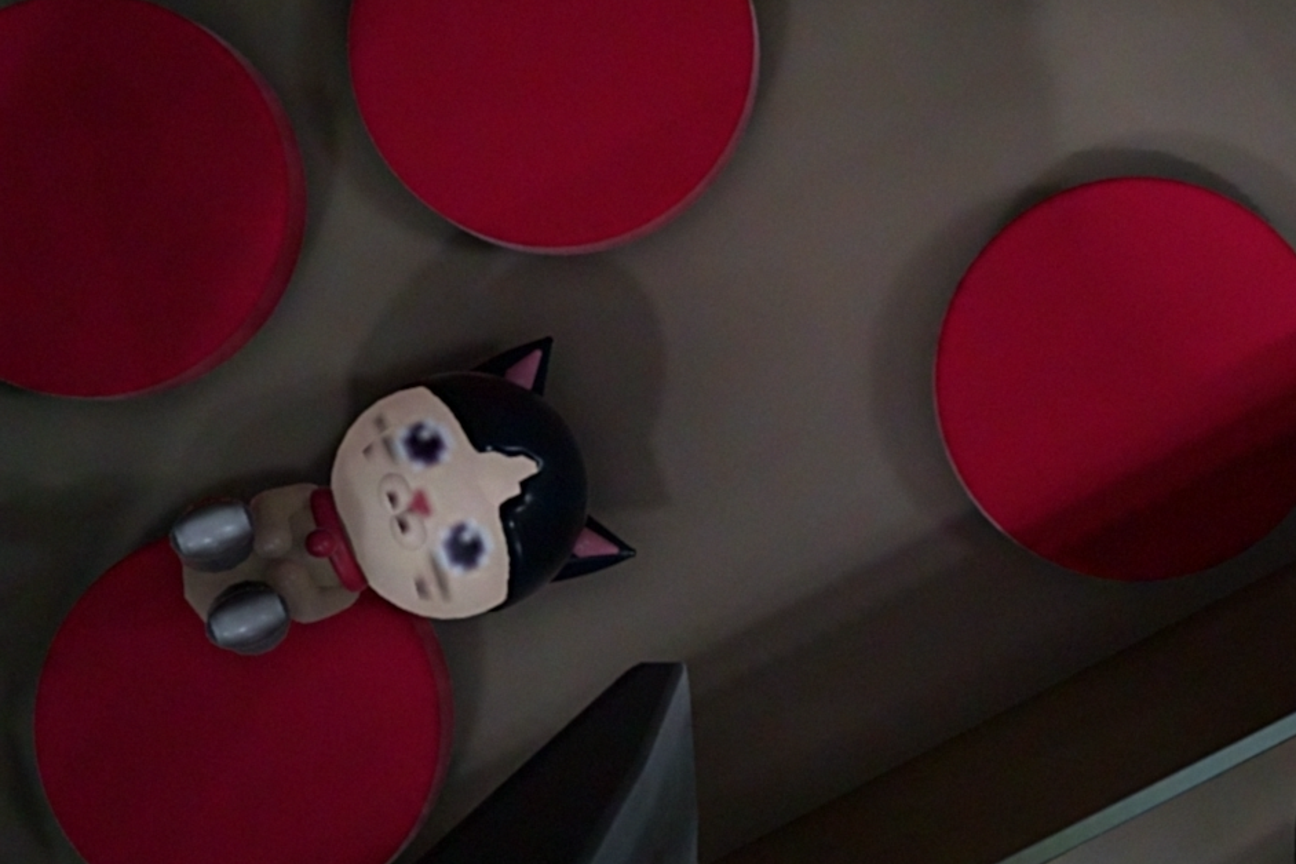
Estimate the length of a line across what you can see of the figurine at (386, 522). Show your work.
Real size ≈ 4.2 cm
Endpoints: (188, 601), (580, 447)
Size in the image = √((580 - 188)² + (601 - 447)²) = 421 px
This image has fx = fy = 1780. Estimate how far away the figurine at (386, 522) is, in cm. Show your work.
Depth = focal length · real size / size in the image = 1780 · 4.2 / 421 = 17.8 cm
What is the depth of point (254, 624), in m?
0.17
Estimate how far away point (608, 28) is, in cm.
19.6
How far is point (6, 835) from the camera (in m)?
0.20
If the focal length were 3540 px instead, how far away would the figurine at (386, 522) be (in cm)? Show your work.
Depth = focal length · real size / size in the image = 3540 · 4.2 / 421 = 35.3 cm
